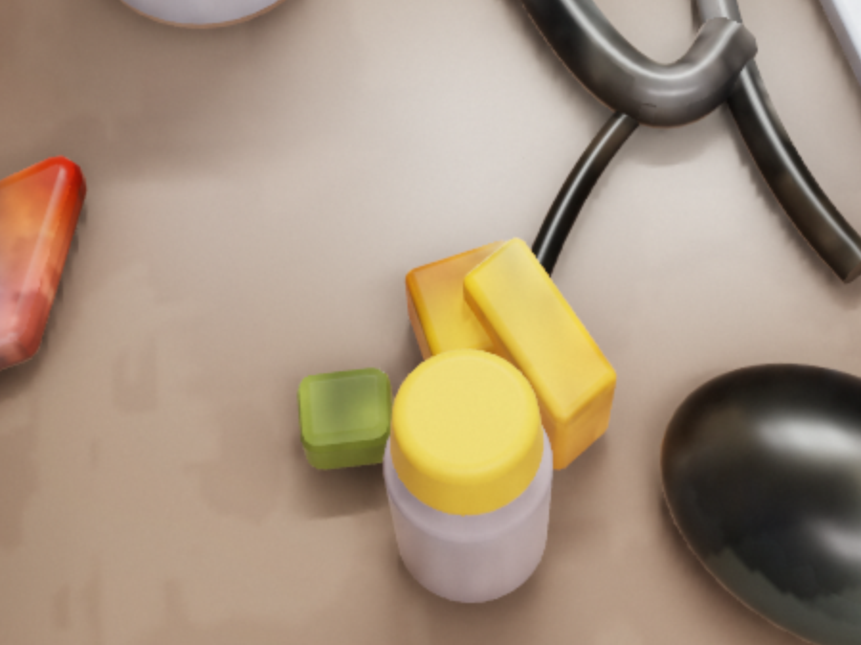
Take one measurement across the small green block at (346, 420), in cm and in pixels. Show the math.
True size: about 2.5 cm
Opposite edges: (340, 371), (352, 466)
Size in pixels = sqrt((352 - 340)^2 + (466 - 371)^2) = 96 px
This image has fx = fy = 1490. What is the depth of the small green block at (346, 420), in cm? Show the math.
Depth = focal length * true size / size in pixels = 1490 * 2.5 / 96 = 38.8 cm
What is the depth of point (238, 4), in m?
0.430
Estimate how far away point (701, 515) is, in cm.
36.1
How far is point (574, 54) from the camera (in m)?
0.420
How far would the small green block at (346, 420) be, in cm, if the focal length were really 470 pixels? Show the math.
Depth = focal length * true size / size in pixels = 470 * 2.5 / 96 = 12.2 cm
